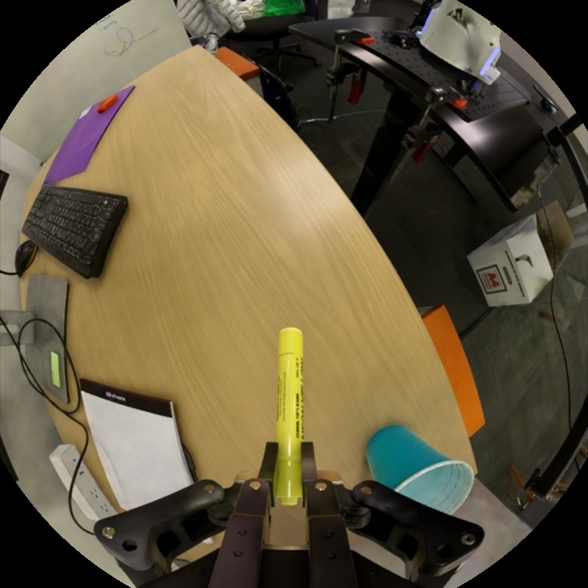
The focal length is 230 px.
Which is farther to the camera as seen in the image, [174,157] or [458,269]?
[458,269]

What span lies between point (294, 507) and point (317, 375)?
0.213 m

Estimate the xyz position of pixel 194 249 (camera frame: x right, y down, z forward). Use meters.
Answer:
(-0.124, -0.056, 0.267)

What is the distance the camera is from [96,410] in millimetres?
245

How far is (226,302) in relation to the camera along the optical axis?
0.259 meters

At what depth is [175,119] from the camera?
29.6 centimetres

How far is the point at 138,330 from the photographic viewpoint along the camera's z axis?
0.859 feet

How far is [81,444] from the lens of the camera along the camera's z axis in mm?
249

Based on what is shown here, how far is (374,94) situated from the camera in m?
1.127

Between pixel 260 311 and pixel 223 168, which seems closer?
pixel 260 311

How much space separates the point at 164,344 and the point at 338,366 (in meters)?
0.215

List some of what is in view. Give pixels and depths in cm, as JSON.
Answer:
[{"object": "yellow marker", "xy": [286, 422], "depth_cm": 12.2}, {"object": "black keyboard", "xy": [76, 227], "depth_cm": 26.1}, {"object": "black cable", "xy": [85, 449], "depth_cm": 19.0}, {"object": "purple sheet", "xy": [84, 142], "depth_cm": 30.9}]

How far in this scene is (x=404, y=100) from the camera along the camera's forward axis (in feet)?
0.956

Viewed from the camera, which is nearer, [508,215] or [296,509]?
[296,509]

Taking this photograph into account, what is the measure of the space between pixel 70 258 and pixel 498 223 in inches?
72.74

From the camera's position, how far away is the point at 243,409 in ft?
0.808

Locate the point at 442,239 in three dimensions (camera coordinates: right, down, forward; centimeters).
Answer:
(77.2, -28.5, 101.3)

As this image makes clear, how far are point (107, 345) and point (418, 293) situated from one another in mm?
1143
